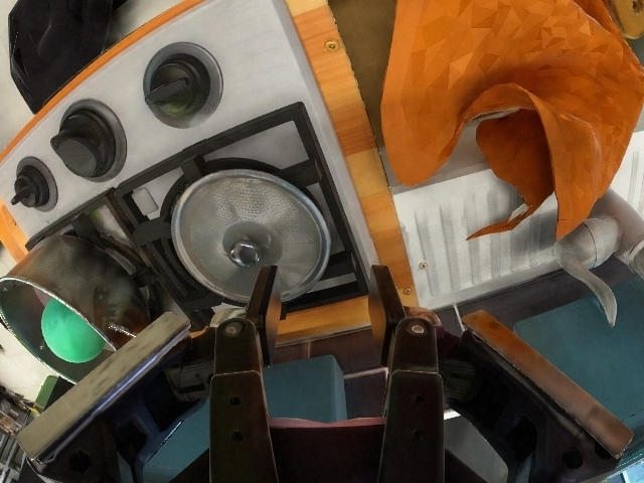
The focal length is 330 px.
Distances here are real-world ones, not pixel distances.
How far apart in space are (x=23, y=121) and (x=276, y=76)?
3.613 ft

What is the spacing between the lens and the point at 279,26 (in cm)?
14.4

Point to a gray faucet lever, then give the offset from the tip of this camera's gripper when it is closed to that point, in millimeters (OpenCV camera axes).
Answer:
(588,236), offset (167, -19, 26)

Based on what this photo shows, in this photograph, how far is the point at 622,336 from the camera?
5.70 inches

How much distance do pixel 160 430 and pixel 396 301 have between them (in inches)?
3.32

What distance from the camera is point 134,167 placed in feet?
0.625

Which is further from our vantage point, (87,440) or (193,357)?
(193,357)

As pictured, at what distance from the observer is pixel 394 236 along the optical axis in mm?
234

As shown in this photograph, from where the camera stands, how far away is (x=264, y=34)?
0.482 feet

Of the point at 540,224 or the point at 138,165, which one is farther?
the point at 540,224

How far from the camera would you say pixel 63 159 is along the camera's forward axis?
16.2 centimetres

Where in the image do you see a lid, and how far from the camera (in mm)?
(207, 240), 194 mm

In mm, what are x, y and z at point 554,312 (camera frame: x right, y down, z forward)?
(161, 49, 187)

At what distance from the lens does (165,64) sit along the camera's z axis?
0.145 meters

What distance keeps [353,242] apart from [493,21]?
0.500 feet

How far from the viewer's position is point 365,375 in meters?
0.244

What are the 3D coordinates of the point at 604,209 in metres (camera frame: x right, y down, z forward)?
(0.198, -0.022, 0.174)

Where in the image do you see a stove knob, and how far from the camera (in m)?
(85, 150), 0.161 m

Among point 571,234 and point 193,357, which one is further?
point 571,234

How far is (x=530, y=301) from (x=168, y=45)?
0.313 metres

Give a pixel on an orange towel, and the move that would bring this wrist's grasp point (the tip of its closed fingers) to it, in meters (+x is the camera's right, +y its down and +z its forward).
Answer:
[469,65], offset (0.074, -0.105, 0.005)
